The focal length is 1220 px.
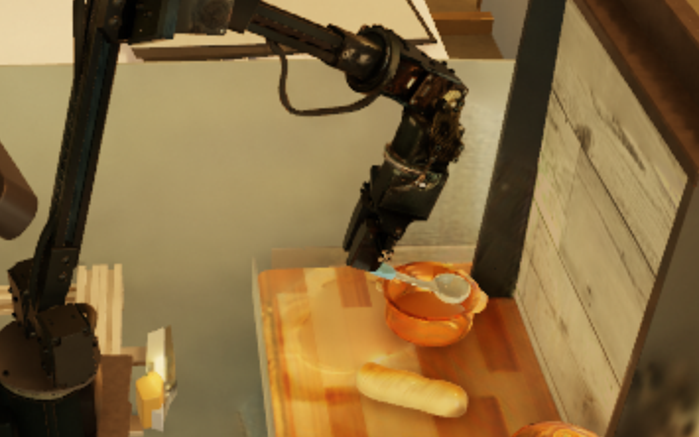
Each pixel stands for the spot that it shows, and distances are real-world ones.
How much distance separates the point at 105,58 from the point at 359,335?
0.45m

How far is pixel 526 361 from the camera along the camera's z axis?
44.16 inches

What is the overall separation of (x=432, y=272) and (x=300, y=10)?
31.8 cm

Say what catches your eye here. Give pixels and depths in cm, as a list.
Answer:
- bread (424, 388): 104.8 cm
- ladle (453, 294): 110.6 cm

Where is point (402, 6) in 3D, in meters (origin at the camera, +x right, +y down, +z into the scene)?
(0.055, -0.223, 1.303)

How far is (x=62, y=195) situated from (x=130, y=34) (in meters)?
0.13

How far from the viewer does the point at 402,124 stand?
3.202 feet

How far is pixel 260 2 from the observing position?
0.83 meters

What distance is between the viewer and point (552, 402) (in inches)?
42.48

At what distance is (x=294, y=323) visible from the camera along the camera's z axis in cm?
114.5

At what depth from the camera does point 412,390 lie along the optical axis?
1048mm

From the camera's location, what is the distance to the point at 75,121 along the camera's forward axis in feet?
2.58

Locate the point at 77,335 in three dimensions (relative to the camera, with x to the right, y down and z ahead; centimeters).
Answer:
(-18.7, 8.1, 82.8)

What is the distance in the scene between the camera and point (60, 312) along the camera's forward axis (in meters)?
0.84
